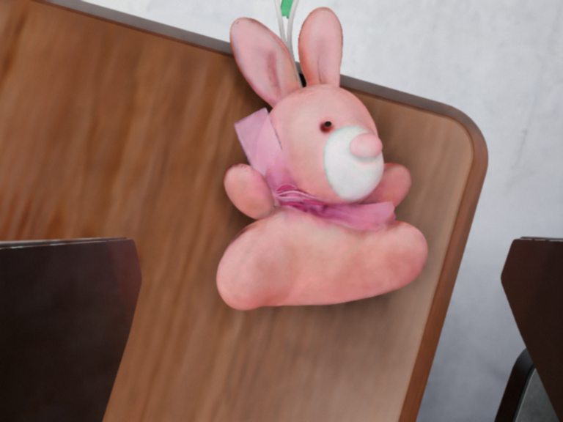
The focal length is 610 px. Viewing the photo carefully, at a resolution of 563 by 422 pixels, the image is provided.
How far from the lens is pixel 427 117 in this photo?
187 mm

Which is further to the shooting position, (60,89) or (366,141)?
(60,89)

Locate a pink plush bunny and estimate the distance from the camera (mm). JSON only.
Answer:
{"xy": [331, 176], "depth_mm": 156}

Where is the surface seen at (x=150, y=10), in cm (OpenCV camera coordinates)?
(-20.2, -31.0, 94.6)

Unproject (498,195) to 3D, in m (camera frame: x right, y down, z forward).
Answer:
(0.330, -0.023, 0.934)

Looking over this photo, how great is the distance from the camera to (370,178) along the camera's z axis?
6.08 inches

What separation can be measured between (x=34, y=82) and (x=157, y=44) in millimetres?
39

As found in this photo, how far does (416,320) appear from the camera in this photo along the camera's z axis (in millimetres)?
185

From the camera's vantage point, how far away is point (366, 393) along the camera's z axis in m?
0.185

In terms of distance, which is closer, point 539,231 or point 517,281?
point 517,281

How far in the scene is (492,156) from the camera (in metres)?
0.935

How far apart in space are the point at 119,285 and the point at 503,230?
0.902m

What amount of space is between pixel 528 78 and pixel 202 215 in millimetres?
875

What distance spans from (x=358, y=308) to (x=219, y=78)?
3.22 inches

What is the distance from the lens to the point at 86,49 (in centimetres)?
18.8

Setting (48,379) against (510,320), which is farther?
(510,320)

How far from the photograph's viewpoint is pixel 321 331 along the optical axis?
18.6 cm

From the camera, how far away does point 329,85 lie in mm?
170
